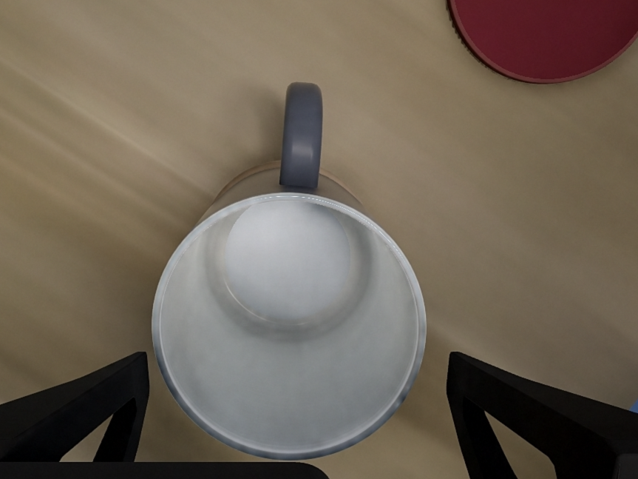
The end effector points straight at pixel x=512, y=15 after shifting 9.5cm to the right and 10.4cm up.
The lateral and vertical move bringing the gripper in line with pixel x=508, y=5 is 9.3cm to the right and 10.7cm up.
The gap between the jaw tips and the cup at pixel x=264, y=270 is about 8.1cm.
In this image, the depth of pixel x=508, y=5 is roughly 24.1cm.
